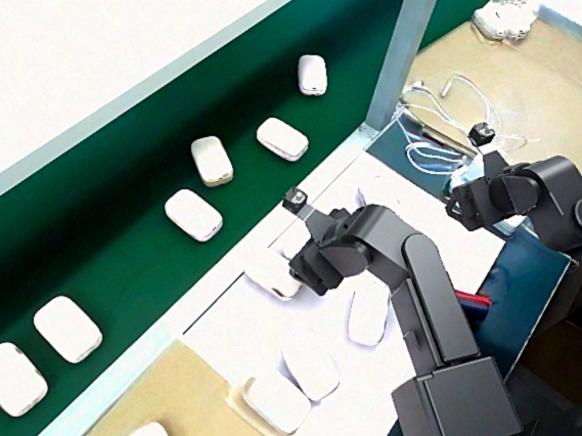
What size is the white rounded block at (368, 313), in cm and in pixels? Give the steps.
Real span: about 9.2 cm
Opposite edges: (363, 341), (375, 283)
Span in the image = sqrt((375 - 363)^2 + (341 - 283)^2) = 59 px
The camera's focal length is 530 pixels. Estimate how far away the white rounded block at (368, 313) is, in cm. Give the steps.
Distance = focal length * real span / span in the image = 530 * 9.2 / 59 = 82.6 cm
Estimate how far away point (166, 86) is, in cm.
107.2
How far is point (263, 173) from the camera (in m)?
0.983
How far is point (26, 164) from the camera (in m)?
0.370
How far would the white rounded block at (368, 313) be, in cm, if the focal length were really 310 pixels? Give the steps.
Distance = focal length * real span / span in the image = 310 * 9.2 / 59 = 48.3 cm
